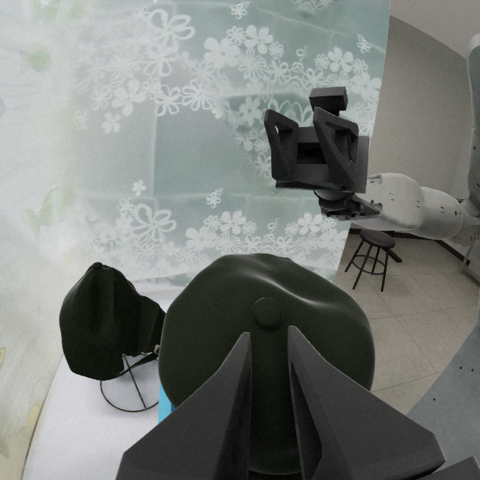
Along the tool axis, the black cap seen at (87, 323) sits beyond the tool tip by 12.2 centimeters.
Relative to the end effector, the black cap seen at (87, 323) falls on the left.
